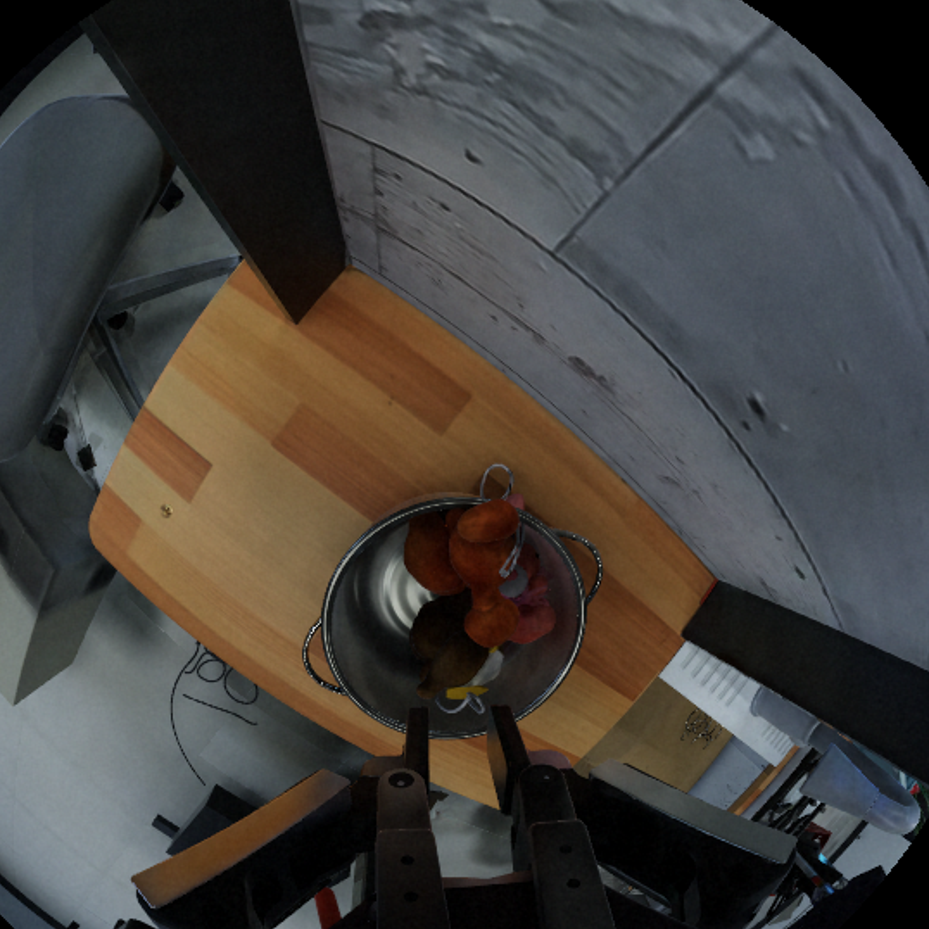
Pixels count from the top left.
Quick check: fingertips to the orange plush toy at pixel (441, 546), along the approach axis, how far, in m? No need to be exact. The orange plush toy at pixel (441, 546) is 0.06 m ahead.
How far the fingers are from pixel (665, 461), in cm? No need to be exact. roughly 15 cm
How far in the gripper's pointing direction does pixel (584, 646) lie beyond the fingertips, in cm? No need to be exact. Approximately 11 cm.
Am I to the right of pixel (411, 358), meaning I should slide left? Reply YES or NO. YES
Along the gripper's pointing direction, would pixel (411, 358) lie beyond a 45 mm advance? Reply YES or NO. YES
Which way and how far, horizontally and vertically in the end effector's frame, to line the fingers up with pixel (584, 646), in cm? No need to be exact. The sideways and vertical offset from the gripper's axis to pixel (584, 646) is 9 cm to the right and 2 cm down.
